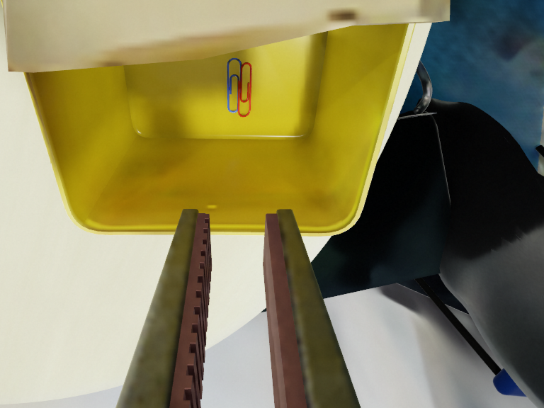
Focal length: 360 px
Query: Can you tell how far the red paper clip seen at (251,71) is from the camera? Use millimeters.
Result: 217 millimeters or so.
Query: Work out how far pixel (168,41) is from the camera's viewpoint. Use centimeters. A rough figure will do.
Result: Looks like 10 centimeters.
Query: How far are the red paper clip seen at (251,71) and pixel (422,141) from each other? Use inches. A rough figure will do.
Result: Close to 18 inches.
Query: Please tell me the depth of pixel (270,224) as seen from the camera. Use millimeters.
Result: That's 93 millimeters.
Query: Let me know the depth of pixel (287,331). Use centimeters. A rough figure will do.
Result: The depth is 7 centimeters.
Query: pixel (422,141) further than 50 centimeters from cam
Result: Yes
